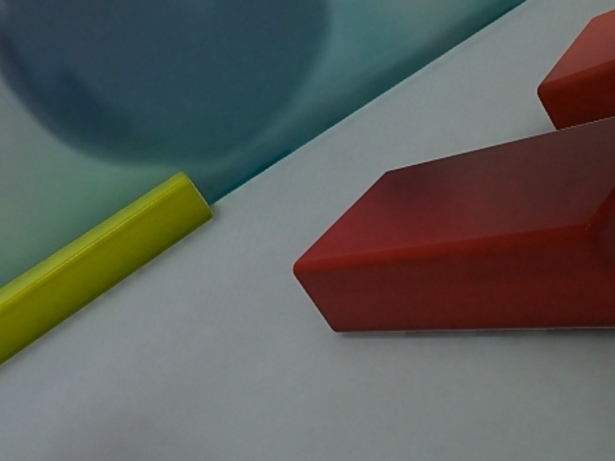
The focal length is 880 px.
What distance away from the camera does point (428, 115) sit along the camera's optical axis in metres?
0.237

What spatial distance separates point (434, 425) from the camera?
0.112m

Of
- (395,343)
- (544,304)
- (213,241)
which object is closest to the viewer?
(544,304)

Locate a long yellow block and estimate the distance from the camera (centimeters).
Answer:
[32, 291], 27.0 centimeters

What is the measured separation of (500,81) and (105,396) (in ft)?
0.409

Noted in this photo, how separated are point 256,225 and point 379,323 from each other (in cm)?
10.7

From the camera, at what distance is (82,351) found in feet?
0.770

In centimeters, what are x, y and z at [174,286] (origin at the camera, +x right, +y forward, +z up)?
(-3.6, 23.7, -1.5)

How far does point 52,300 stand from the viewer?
0.890 ft

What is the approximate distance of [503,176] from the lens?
0.126 metres

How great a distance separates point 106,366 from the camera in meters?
0.212

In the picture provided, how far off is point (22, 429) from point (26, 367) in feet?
0.160

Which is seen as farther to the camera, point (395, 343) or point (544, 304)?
point (395, 343)

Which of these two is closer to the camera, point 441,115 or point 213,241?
point 441,115

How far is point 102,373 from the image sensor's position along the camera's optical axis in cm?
20.9

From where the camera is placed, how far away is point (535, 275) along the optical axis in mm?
108

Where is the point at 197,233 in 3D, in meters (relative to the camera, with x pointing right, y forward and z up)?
(-0.034, 0.273, -0.001)
